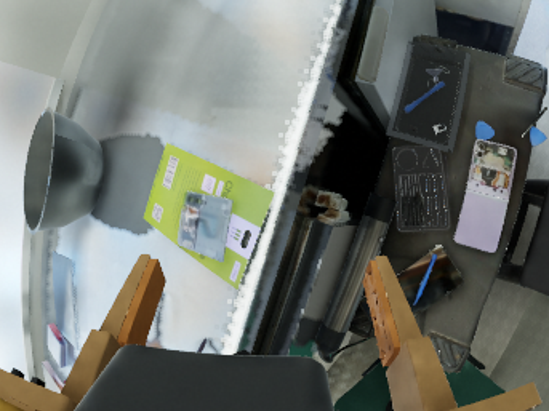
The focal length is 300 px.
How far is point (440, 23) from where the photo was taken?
809 mm

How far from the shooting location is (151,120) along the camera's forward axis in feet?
1.384

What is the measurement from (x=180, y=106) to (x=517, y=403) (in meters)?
0.430

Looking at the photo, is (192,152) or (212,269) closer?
(212,269)

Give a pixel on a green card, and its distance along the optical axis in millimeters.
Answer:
[160, 208], 389 millimeters

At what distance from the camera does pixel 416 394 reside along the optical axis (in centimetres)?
5.7

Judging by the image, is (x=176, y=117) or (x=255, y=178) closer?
(x=255, y=178)

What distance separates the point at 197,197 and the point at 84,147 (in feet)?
0.842

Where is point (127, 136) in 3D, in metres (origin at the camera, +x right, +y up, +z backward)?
(-0.246, 0.113, -0.457)

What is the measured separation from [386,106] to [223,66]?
247 millimetres

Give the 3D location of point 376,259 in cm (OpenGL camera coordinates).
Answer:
(3.5, -1.9, -9.8)

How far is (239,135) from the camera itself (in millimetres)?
327

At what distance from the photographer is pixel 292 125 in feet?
0.959

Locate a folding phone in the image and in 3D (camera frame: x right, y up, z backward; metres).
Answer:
(492, 208), at (0.328, -0.006, -0.377)

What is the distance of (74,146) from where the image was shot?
16.13 inches

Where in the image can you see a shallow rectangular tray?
[421, 117]

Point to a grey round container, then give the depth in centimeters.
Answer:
(64,159), 38.9 centimeters

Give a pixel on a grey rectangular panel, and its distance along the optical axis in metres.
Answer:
(389, 13), 0.335 metres

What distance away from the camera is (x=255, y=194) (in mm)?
307

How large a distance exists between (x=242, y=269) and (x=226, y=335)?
0.085 m

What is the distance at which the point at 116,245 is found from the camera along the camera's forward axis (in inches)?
17.93
